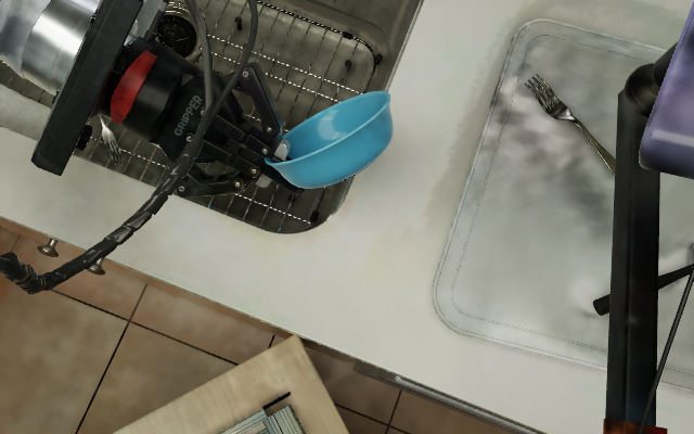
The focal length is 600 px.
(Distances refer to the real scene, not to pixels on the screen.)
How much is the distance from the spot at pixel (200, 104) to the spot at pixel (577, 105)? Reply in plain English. The distance from the spot at pixel (200, 104) to the spot at pixel (577, 105) is 452 millimeters.
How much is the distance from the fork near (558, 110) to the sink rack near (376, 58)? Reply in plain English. The distance from the fork near (558, 110) to the sink rack near (376, 58) is 344 millimeters.
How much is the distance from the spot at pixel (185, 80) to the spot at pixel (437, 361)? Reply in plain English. The distance from the spot at pixel (185, 80) to the spot at pixel (437, 361) is 376 millimeters.
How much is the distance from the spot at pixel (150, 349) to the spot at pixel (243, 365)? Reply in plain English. The distance from the spot at pixel (150, 349) to the spot at pixel (243, 365) is 782 millimeters.
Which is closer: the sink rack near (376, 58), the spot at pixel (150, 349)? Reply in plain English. In the comparison between the sink rack near (376, 58) and the spot at pixel (150, 349), the closer to the camera is the sink rack near (376, 58).
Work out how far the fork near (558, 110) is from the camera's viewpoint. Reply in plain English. The camera sees the fork near (558, 110) at a depth of 699 millimeters.
